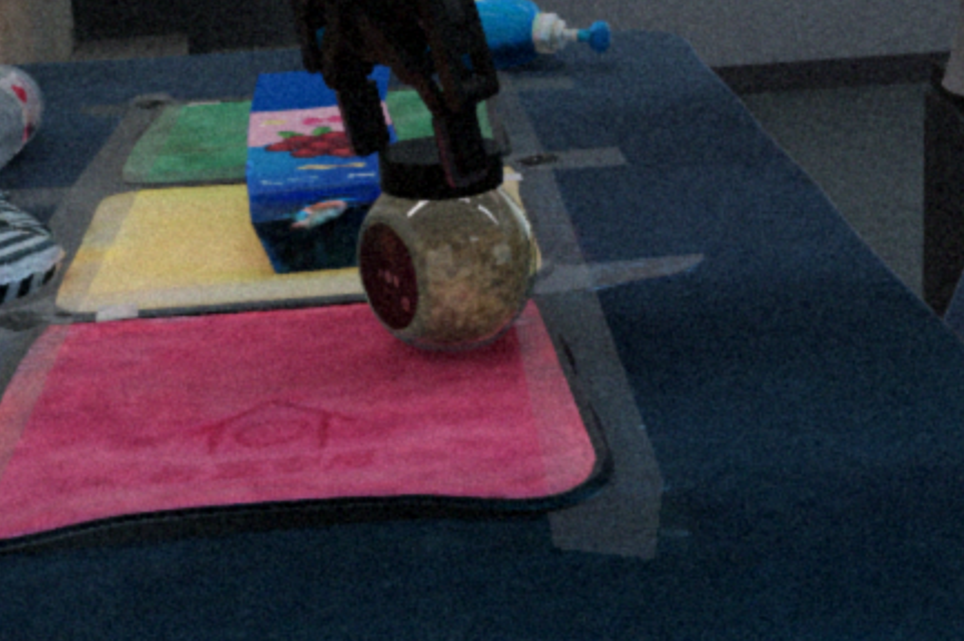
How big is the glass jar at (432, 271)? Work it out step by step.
Real span ≈ 9.4 cm
Endpoints: (360, 276), (536, 265)
Apparent span = √((536 − 360)² + (276 − 265)²) = 176 px
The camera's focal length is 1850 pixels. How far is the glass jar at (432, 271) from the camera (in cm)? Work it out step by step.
Distance from the camera = focal length × real span / apparent span = 1850 × 9.4 / 176 = 98.8 cm
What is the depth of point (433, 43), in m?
0.865
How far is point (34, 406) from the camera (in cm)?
90.9
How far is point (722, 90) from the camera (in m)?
1.564
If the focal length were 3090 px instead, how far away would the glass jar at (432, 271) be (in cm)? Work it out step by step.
Distance from the camera = focal length × real span / apparent span = 3090 × 9.4 / 176 = 165.0 cm
